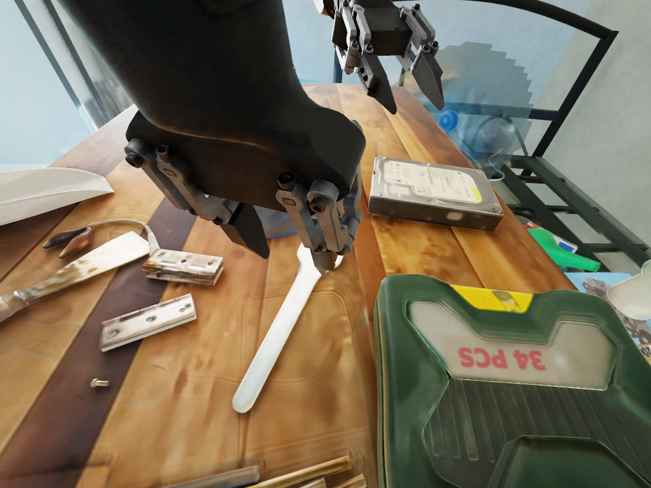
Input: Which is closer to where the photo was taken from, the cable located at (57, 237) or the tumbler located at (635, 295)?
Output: cable
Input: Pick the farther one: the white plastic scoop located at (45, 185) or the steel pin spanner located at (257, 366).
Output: white plastic scoop
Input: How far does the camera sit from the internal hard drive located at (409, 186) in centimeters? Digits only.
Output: 32.7
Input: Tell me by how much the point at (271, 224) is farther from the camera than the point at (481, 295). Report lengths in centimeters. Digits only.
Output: 9.2
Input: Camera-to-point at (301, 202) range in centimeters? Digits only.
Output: 9.8
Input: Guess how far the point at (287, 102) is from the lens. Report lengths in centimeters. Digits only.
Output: 8.3
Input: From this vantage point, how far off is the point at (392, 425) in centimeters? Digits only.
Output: 13.6
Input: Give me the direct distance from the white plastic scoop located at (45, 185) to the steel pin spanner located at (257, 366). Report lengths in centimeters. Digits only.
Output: 35.2
